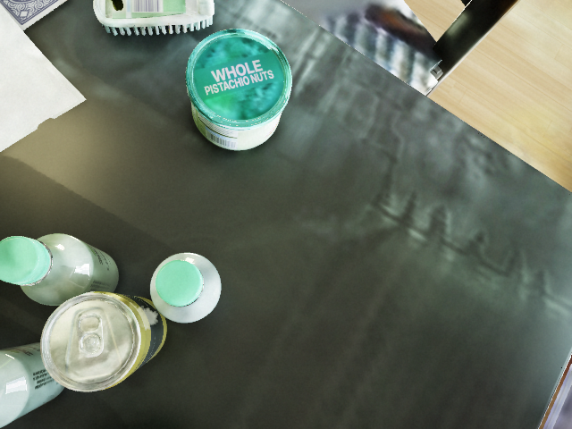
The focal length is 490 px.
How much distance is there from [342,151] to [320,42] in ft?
0.377

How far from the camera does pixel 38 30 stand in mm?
456

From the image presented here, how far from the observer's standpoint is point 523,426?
44.9 cm

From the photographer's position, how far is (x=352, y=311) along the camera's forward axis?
447 millimetres

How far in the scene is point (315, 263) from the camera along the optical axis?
0.451 m

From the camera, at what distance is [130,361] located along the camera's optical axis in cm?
28.1

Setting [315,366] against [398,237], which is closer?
[315,366]

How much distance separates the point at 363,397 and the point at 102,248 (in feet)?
0.863

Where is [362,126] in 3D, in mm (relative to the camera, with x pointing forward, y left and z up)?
(482, -75, 86)

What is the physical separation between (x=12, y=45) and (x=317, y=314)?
0.367 m

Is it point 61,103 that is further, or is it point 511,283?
point 511,283

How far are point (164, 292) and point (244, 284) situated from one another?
173 mm

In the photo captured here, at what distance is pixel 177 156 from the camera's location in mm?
451

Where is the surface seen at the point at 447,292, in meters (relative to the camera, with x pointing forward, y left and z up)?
(0.462, -0.152, -0.074)

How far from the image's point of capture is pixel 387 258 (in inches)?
18.13

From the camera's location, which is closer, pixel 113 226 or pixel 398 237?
pixel 113 226

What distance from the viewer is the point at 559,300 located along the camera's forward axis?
18.76 inches
